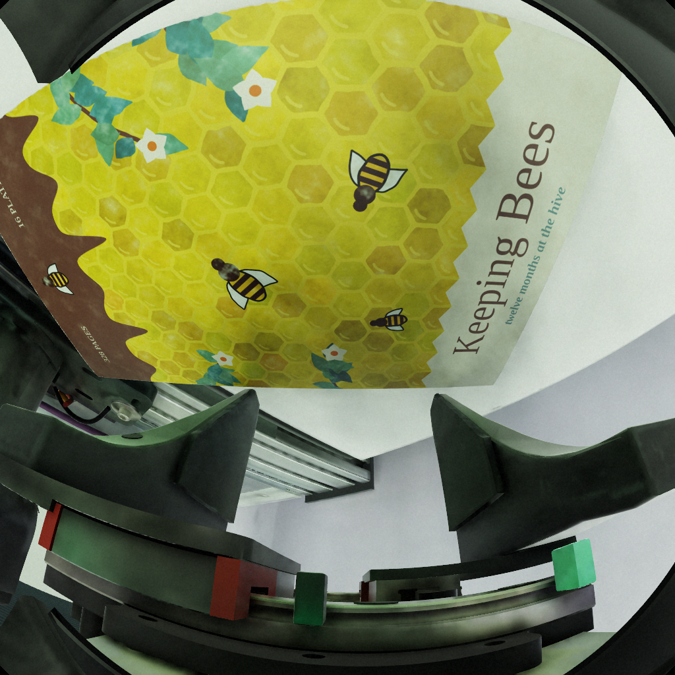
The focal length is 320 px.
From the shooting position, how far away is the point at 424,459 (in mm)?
273

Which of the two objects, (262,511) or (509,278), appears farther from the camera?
(262,511)

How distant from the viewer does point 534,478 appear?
0.061 meters

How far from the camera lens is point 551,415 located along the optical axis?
0.688 feet

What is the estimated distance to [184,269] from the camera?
8.8 cm

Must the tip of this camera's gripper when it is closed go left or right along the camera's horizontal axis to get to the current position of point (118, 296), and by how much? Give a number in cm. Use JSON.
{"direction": "left", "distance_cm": 8.0}

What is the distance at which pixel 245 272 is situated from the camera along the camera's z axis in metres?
0.089

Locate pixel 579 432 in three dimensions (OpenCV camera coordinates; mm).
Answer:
(178, 70, 185)

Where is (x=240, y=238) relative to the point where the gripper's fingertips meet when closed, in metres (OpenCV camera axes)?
(-0.029, -0.049, -0.066)

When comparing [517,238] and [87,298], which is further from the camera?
[87,298]

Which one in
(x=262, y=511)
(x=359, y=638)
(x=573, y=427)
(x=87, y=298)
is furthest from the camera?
(x=262, y=511)

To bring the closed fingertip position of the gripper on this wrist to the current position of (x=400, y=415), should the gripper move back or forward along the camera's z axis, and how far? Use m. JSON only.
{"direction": "forward", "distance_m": 0.045}

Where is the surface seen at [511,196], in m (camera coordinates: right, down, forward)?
(0.043, -0.035, 0.067)

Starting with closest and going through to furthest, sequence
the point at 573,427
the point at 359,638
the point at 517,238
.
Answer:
the point at 359,638
the point at 517,238
the point at 573,427

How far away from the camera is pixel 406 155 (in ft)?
0.204

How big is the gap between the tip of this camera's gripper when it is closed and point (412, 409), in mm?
61

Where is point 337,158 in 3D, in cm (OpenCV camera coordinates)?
(0.0, -3.9, 6.3)

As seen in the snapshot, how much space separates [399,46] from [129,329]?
12.5 cm

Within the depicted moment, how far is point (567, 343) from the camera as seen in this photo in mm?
141

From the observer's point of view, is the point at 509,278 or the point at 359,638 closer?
the point at 359,638

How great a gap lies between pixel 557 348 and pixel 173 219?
17.8 centimetres

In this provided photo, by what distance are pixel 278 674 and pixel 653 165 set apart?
0.168 meters

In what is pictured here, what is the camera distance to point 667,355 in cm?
15.3

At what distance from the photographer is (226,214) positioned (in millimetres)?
74

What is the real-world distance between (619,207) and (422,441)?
0.825 ft

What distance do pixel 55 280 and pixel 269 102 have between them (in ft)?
0.339

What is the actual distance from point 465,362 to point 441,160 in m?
0.078
